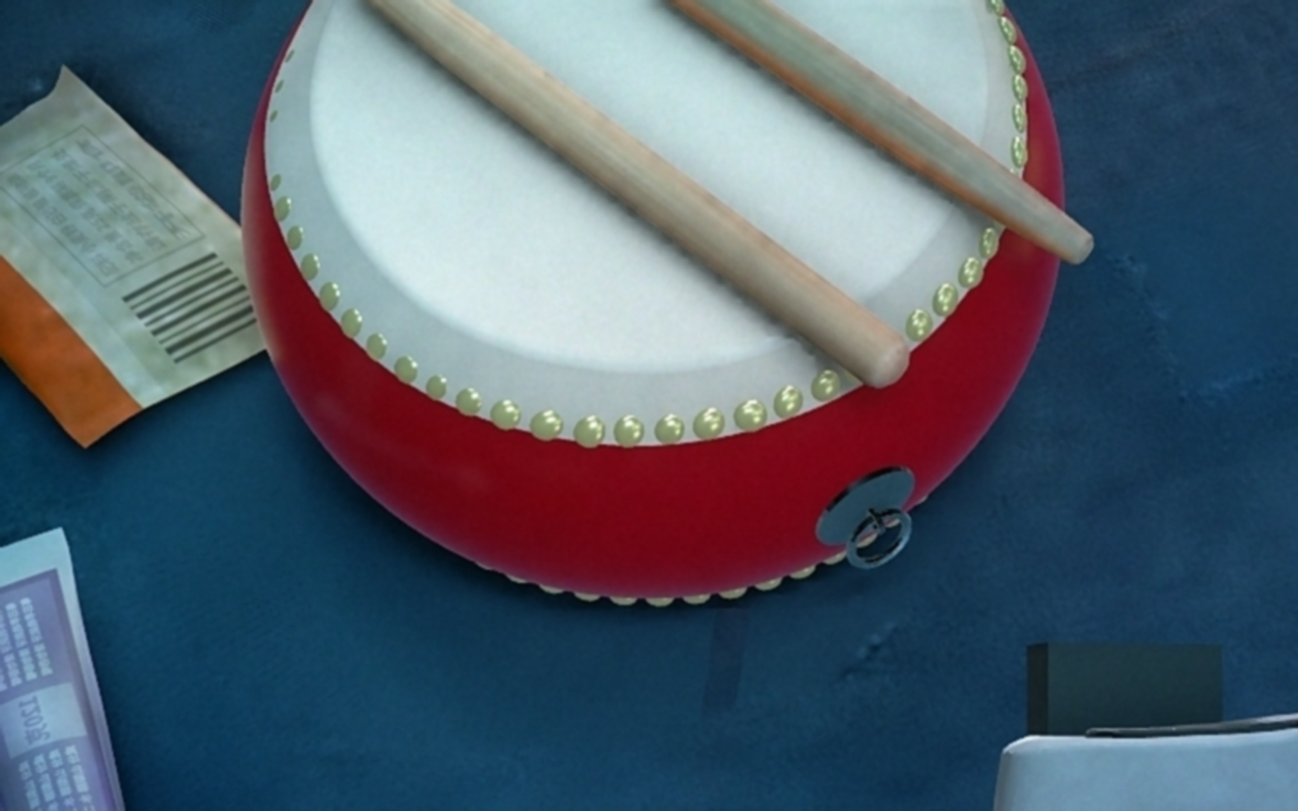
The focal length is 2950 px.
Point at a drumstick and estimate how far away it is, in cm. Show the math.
Position in the image: (729, 244)
Edges: (623, 201), (659, 154)
Apparent size = sqrt((659 - 623)**2 + (201 - 154)**2) = 59 px
True size ~ 1.5 cm
Distance = focal length * true size / apparent size = 2950 * 1.5 / 59 = 75.0 cm
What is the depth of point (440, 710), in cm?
85.2
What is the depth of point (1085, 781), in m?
0.40
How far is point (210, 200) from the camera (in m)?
0.94
